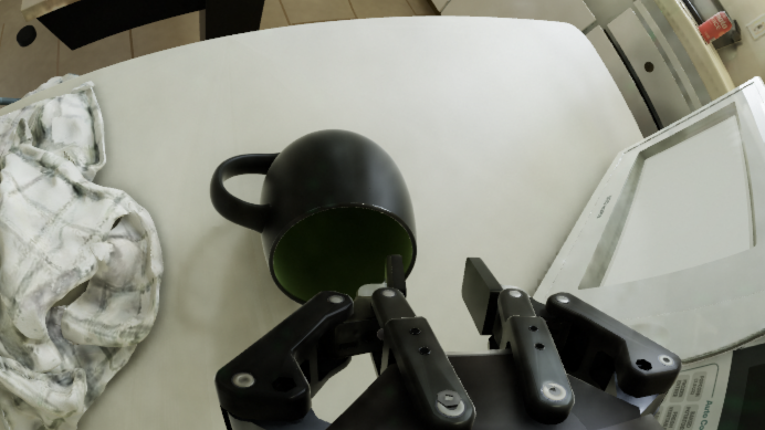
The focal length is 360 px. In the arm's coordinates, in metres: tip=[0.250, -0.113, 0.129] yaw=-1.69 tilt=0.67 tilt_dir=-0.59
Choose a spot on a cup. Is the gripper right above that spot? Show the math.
Cup: at (325, 226)
Spot straight below the gripper: (370, 286)
Offset right in the picture ≈ -0.023 m
Offset up in the picture ≈ 0.053 m
Picture right, in the arm's axes = (cos(yaw), sin(yaw)) = (cos(-1.69), sin(-1.69)) = (-0.119, -0.993)
Picture up, in the arm's axes = (-sin(yaw), cos(yaw)) = (0.993, -0.119)
Move = offset right * picture right + offset up * picture up = -0.023 * (-0.119, -0.993) + 0.053 * (0.993, -0.119) = (0.055, 0.017) m
New position = tip + move = (0.250, -0.113) + (0.055, 0.017) = (0.305, -0.096) m
Length of the move = sqrt(0.055^2 + 0.017^2) = 0.058 m
Lined up (within 0.02 m)? 0.058 >= 0.02, so no
